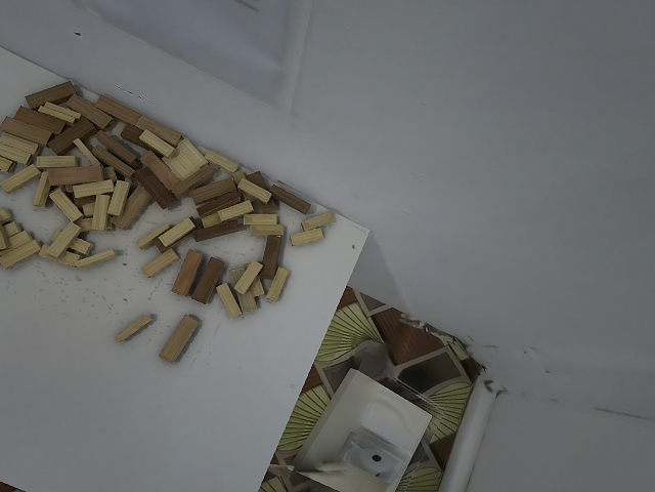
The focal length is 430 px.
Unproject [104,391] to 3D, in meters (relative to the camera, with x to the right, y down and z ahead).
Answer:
(-0.305, 0.198, 0.586)

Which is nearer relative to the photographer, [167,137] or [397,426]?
[167,137]

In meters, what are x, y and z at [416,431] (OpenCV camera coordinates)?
(0.227, 0.473, 1.098)

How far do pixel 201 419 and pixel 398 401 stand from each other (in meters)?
0.638

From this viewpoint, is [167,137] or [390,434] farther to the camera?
[390,434]

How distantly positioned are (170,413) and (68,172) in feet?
1.194

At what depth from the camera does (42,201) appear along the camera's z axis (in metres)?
0.605

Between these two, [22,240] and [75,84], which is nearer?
[22,240]

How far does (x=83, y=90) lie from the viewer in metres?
0.661

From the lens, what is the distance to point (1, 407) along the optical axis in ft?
1.838

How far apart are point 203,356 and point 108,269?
185mm

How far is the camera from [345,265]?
684 mm

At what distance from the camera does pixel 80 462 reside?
564mm

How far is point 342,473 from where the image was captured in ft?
3.428

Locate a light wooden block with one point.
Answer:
(174, 346)

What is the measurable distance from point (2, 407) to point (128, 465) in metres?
0.179

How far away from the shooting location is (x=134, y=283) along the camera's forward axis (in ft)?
2.035

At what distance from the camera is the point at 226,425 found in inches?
23.85
